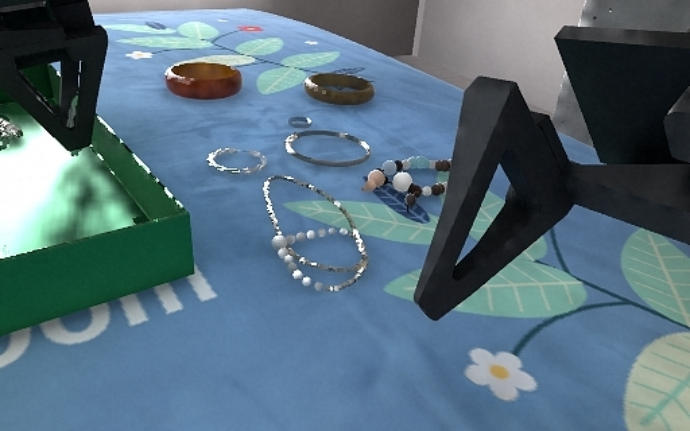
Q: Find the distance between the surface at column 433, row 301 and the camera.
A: about 17.8 cm
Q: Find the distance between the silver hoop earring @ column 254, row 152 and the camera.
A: about 39.8 cm
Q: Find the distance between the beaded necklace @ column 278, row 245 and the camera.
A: about 28.8 cm
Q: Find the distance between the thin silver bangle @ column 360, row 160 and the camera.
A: about 40.8 cm
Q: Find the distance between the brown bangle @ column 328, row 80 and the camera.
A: about 57.6 cm
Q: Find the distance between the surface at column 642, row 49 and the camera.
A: about 15.5 cm
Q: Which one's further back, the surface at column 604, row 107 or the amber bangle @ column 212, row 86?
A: the amber bangle @ column 212, row 86
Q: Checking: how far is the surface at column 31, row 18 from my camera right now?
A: about 33.5 cm
